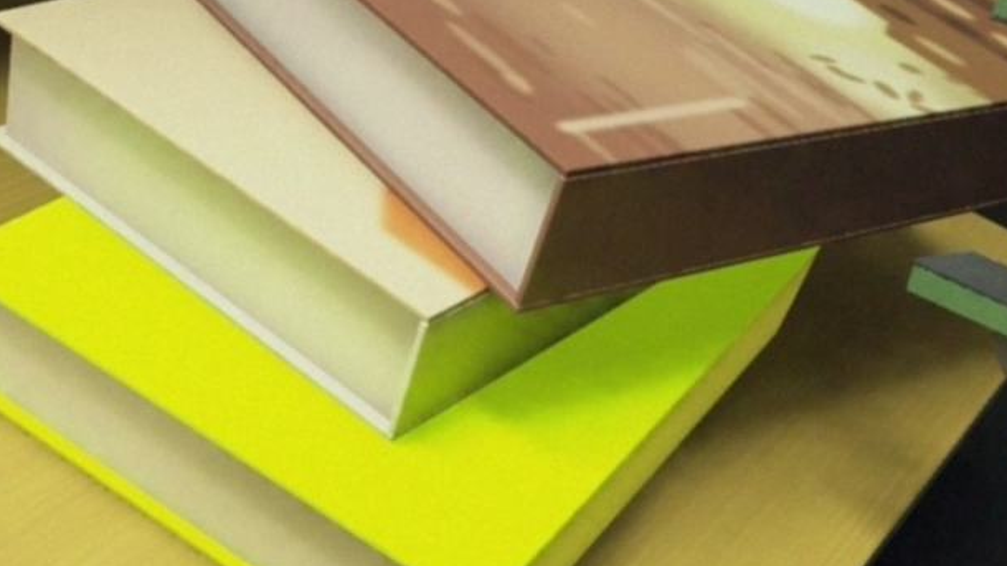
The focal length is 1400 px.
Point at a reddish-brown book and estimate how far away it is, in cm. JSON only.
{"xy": [388, 4], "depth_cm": 36.1}
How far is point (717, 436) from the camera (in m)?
0.455
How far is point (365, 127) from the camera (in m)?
0.380
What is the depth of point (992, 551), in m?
0.738
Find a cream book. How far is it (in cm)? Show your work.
Position in the image: (119, 109)
Opposite edges: (25, 6), (524, 362)
Apparent size = √((524 - 25)² + (362 - 6)²) = 613 px
Real size ≈ 17.6 cm
Distance from the camera = focal length × real size / apparent size = 1400 × 17.6 / 613 = 40.2 cm
